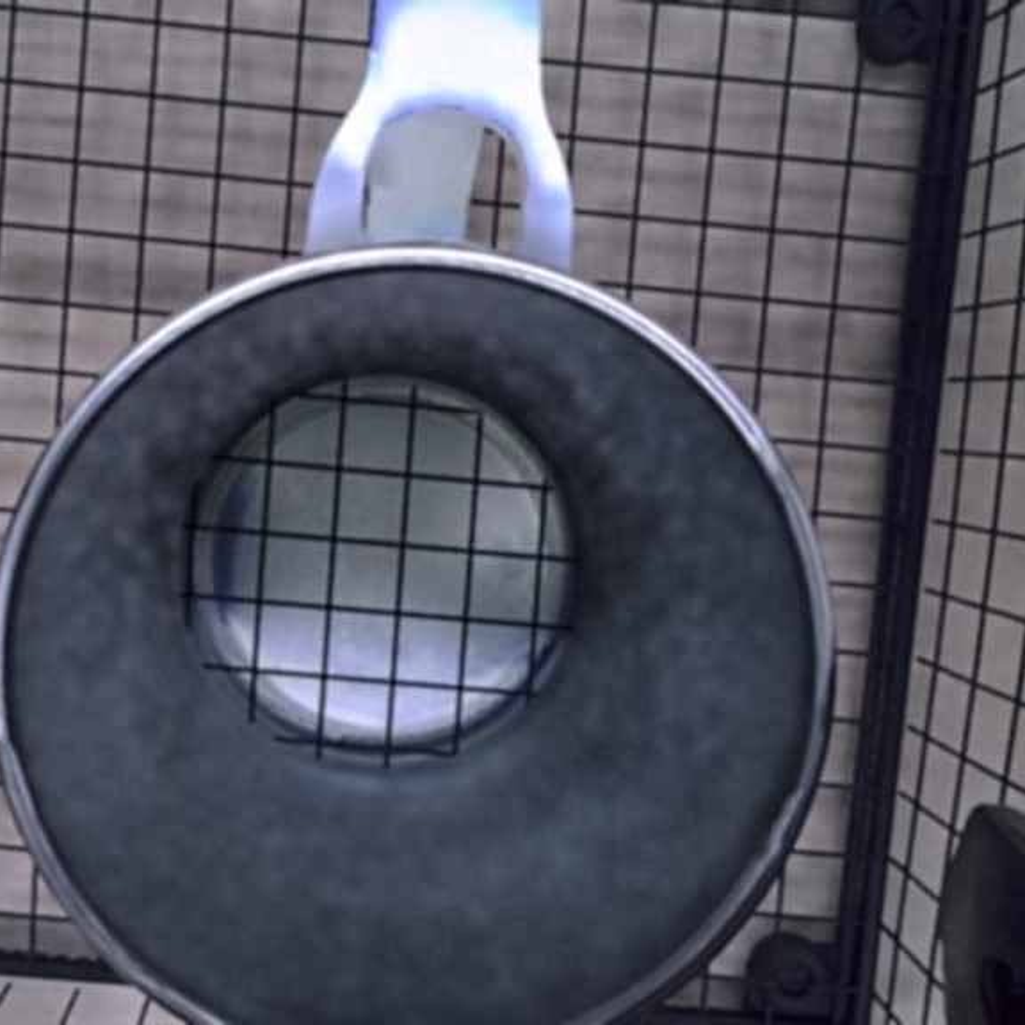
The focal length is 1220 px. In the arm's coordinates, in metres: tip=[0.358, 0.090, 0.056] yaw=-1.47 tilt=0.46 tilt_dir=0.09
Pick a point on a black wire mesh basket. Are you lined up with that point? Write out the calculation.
Black wire mesh basket: pixel (824, 968)
Spot straight below the gripper: (367, 635)
Error right in the image ≈ 0.086 m
Error up in the image ≈ -0.064 m
Image right, in the arm's axes = (cos(yaw), sin(yaw)) = (cos(-1.47), sin(-1.47)) = (0.101, -0.995)
Image up, in the arm's axes = (-sin(yaw), cos(yaw)) = (0.995, 0.101)
Move = error right × image right + error up × image up = 0.086 × (0.101, -0.995) + (-0.064) × (0.995, 0.101) = (-0.055, -0.092) m
Target = tip + move = (0.358, 0.090) + (-0.055, -0.092) = (0.303, -0.002) m
Length of the move = √((-0.055)² + (-0.092)²) = 0.107 m
Lined up (within 0.02 m)? 0.107 ≥ 0.02, so no
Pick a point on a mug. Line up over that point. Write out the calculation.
Mug: pixel (669, 591)
Spot straight below the gripper: (367, 635)
Error right in the image ≈ 0.042 m
Error up in the image ≈ 0.015 m
Image right, in the arm's axes = (cos(yaw), sin(yaw)) = (cos(-1.47), sin(-1.47)) = (0.101, -0.995)
Image up, in the arm's axes = (-sin(yaw), cos(yaw)) = (0.995, 0.101)
Move = error right × image right + error up × image up = 0.042 × (0.101, -0.995) + 0.015 × (0.995, 0.101) = (0.019, -0.040) m
Target = tip + move = (0.358, 0.090) + (0.019, -0.040) = (0.377, 0.050) m
Length of the move = √(0.019² + (-0.040)²) = 0.044 m
Lined up already (within 0.02 m)? 0.044 ≥ 0.02, so no
